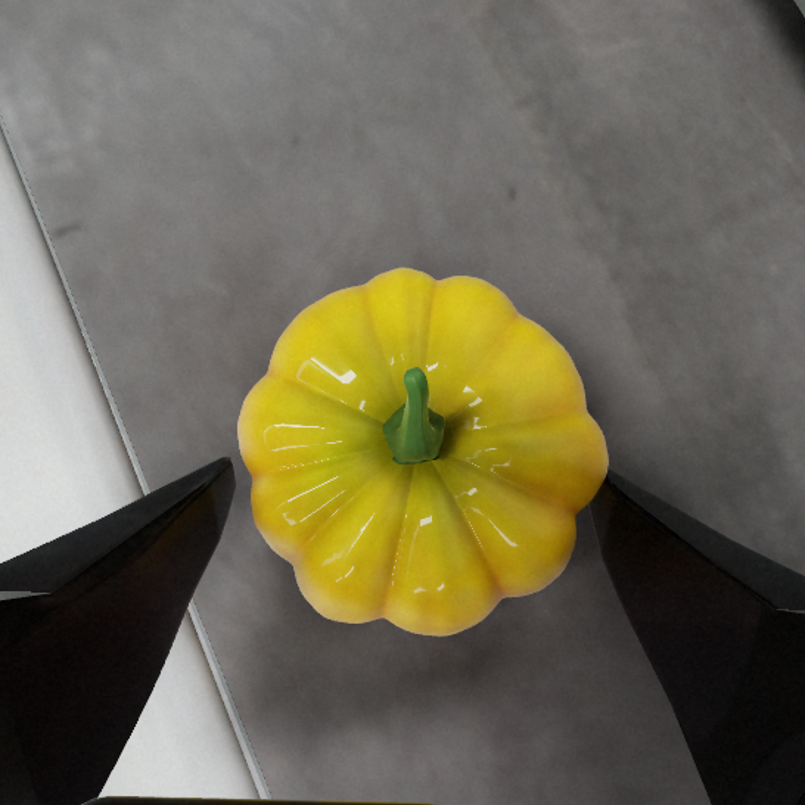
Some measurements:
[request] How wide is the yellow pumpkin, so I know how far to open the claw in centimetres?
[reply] 7.1 cm
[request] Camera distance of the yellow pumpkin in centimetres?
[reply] 9.1 cm
